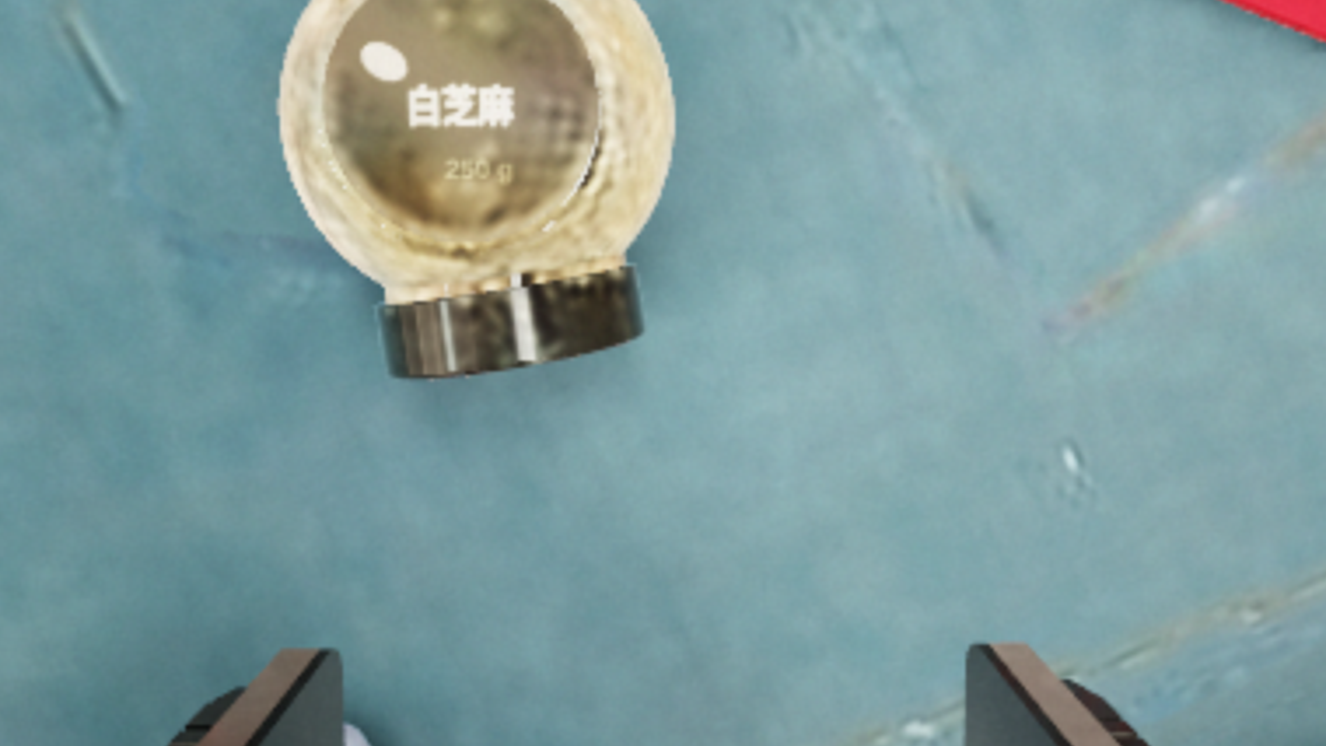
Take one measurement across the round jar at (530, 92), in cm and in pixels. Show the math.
Physical size: about 8.7 cm
Edge pixels: (279, 135), (668, 70)
Size in the image = sqrt((668 - 279)^2 + (135 - 70)^2) = 394 px
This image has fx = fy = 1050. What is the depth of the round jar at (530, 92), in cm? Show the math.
Depth = focal length * physical size / size in the image = 1050 * 8.7 / 394 = 23.2 cm
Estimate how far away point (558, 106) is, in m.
0.223
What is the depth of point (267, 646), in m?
0.305
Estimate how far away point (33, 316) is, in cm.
29.2
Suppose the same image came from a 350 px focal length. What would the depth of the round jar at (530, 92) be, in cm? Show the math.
Depth = focal length * physical size / size in the image = 350 * 8.7 / 394 = 7.7 cm
